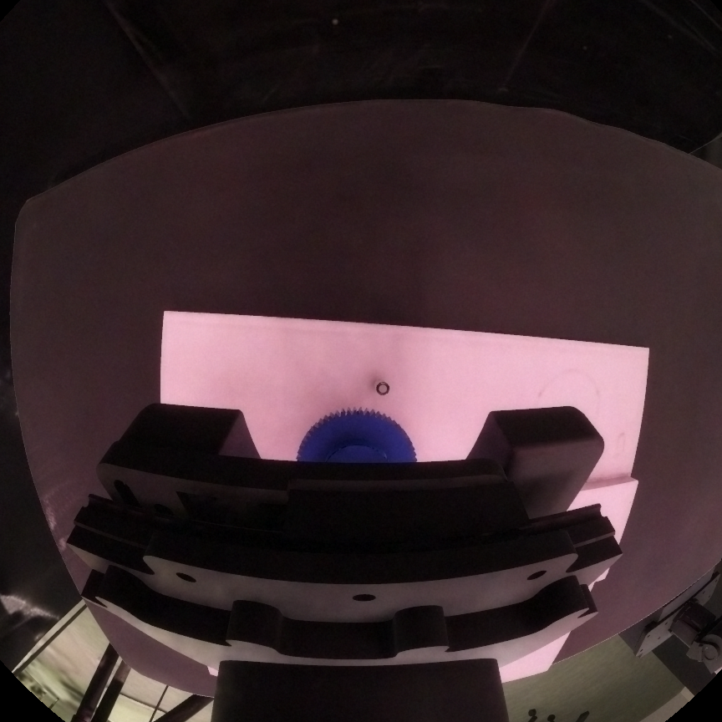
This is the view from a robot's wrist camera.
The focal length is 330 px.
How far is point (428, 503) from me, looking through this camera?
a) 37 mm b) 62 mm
a)
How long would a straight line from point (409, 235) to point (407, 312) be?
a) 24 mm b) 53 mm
b)
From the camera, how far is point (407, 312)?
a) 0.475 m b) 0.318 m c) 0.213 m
c)
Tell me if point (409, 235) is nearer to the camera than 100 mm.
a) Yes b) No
b)
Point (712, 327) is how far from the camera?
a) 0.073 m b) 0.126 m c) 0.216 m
c)
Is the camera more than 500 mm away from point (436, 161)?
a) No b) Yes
a)
